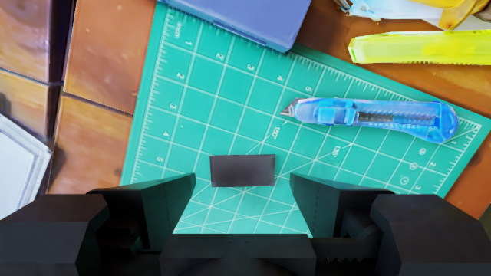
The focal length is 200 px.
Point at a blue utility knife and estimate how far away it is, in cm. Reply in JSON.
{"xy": [439, 121], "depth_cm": 16.8}
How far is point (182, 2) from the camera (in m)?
0.131
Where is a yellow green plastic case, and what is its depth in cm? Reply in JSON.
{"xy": [467, 48], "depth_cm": 15.4}
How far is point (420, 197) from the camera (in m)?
0.089
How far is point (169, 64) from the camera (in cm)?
16.0
